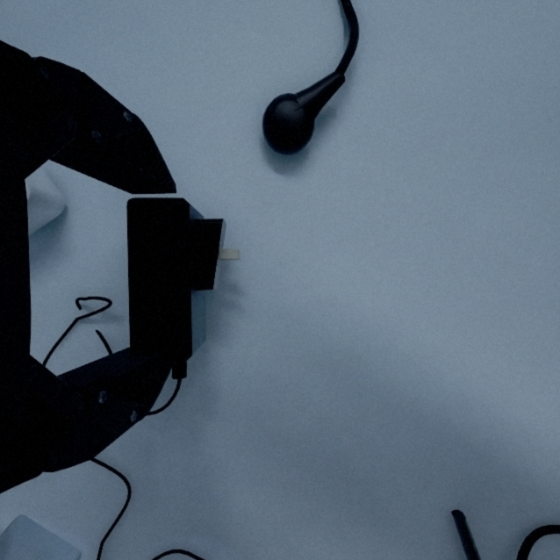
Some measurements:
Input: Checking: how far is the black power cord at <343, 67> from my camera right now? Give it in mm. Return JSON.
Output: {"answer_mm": 201}
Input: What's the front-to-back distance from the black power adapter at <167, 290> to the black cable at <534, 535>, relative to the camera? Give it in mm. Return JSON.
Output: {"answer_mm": 67}
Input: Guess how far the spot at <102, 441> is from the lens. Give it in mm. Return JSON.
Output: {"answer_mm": 117}
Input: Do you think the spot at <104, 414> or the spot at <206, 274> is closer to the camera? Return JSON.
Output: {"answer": "spot at <104, 414>"}
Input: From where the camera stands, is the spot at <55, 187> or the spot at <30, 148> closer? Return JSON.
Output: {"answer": "spot at <30, 148>"}
